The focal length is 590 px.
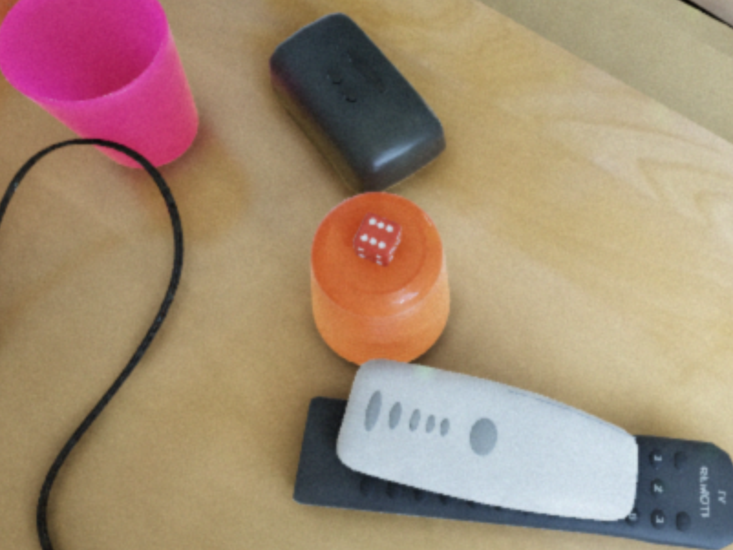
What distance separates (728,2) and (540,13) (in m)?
0.157

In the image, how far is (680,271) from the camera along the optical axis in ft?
1.087

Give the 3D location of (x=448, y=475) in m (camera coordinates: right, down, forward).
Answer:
(0.035, 0.084, 0.250)

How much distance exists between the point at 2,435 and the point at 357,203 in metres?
0.217

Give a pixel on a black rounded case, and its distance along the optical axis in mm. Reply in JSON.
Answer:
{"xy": [366, 92], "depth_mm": 328}

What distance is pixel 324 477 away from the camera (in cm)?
28.6

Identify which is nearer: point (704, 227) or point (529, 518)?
point (529, 518)

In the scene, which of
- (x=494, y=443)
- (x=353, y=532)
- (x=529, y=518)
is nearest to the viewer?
(x=494, y=443)

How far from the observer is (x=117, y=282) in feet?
1.140

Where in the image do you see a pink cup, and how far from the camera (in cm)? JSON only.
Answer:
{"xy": [110, 84], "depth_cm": 36.4}

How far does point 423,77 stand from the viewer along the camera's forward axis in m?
0.380

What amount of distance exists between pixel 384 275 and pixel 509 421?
83 millimetres

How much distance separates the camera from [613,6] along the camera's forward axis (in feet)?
1.510

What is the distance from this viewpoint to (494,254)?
1.117 feet

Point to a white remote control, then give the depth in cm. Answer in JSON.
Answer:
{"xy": [390, 428], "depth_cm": 25.8}

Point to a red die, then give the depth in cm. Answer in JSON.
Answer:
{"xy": [379, 249], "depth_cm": 23.8}

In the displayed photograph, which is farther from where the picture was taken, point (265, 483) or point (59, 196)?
point (59, 196)

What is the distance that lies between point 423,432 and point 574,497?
70 mm

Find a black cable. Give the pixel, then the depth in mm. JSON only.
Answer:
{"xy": [44, 536], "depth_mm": 303}

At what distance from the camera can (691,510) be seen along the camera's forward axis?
270 millimetres

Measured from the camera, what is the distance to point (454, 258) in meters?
0.341

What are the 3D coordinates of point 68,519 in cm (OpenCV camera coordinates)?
(-14.0, 11.7, 31.2)
